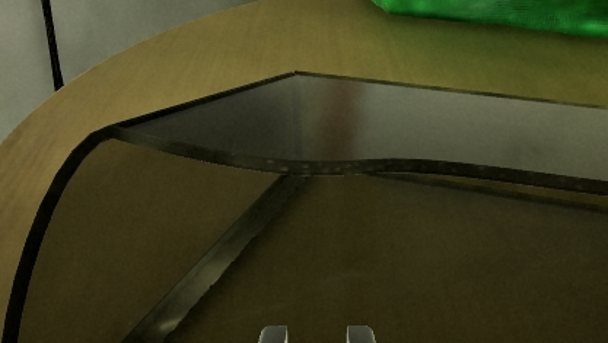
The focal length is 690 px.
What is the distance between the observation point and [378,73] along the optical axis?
493 mm

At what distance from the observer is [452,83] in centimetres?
47.0

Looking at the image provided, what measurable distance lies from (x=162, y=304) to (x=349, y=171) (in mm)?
109

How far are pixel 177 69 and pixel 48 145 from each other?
140mm

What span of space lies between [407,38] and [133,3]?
0.392 metres

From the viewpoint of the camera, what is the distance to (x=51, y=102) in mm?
464

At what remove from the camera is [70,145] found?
1.318 feet

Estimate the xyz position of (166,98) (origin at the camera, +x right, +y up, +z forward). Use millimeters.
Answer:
(-92, 49, 464)

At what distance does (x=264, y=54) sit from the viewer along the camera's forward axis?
542 millimetres

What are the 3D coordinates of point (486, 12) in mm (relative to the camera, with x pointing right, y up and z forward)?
(156, 136, 584)

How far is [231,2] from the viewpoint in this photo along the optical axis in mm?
957

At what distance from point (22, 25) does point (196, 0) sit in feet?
0.828

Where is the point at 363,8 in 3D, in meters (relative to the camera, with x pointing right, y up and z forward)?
(0.058, 0.158, 0.664)

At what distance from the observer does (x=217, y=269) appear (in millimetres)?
281

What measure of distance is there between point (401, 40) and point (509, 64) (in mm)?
100

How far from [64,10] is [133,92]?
327mm

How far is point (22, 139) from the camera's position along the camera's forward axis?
1.350ft

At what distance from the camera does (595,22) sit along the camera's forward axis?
1.776ft
